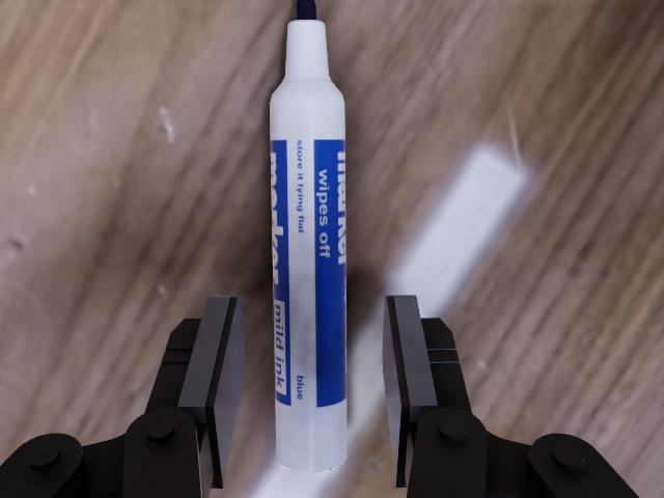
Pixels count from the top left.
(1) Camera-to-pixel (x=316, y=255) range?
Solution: 6.8 inches
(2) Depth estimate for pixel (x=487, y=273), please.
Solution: 7.6 inches
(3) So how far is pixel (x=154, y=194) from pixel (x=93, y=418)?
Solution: 2.5 inches
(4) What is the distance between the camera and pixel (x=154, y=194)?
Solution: 7.5 inches
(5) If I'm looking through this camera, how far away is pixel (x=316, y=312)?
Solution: 6.9 inches
